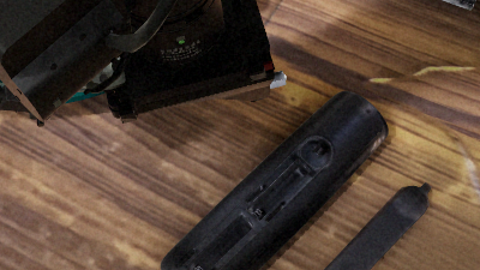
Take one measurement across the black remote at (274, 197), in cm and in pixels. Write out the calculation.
Real size ≈ 5.0 cm
Endpoints: (250, 172), (302, 227)
Size in pixels = √((302 - 250)² + (227 - 172)²) = 76 px
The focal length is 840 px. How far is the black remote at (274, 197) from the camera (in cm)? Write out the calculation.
Distance from the camera = focal length · real size / size in pixels = 840 · 5.0 / 76 = 55.3 cm
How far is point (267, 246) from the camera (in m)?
0.541
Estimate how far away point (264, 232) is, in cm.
54.2
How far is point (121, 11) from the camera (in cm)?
40.0
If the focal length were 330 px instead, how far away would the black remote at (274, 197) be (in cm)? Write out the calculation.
Distance from the camera = focal length · real size / size in pixels = 330 · 5.0 / 76 = 21.7 cm
